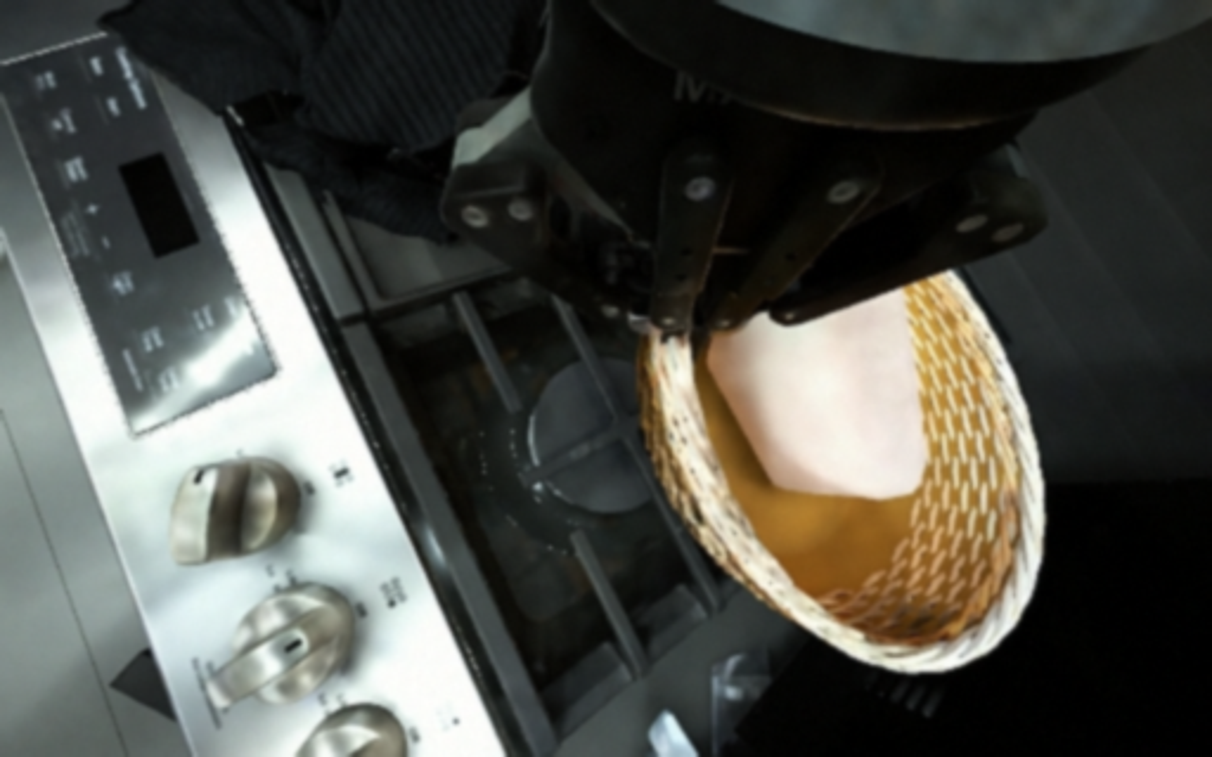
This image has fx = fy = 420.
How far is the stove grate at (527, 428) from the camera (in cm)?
24.2
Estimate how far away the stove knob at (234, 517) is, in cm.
21.0
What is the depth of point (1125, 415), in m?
0.39
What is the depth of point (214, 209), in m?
0.25
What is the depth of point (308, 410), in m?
0.24
